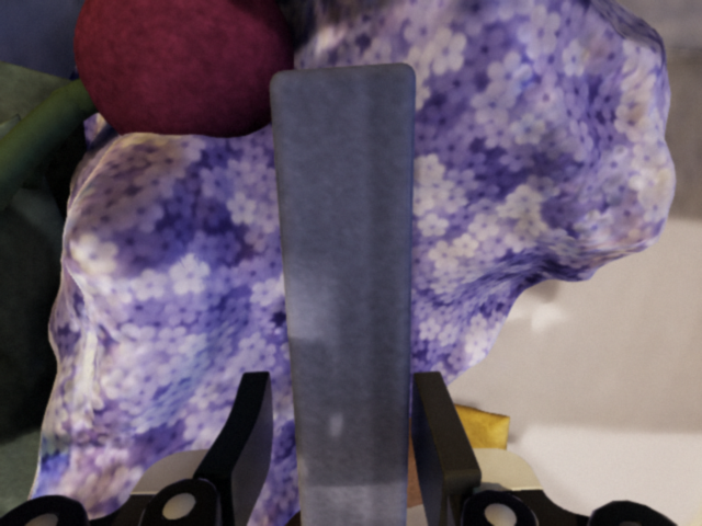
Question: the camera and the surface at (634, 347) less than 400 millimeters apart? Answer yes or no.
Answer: Yes.

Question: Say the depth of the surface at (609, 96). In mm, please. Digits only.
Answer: 99

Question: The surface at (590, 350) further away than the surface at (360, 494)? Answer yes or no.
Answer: Yes.

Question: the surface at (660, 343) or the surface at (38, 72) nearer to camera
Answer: surface at (38, 72)

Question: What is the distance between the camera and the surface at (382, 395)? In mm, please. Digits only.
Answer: 97

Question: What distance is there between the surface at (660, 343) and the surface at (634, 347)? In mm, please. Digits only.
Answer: 13

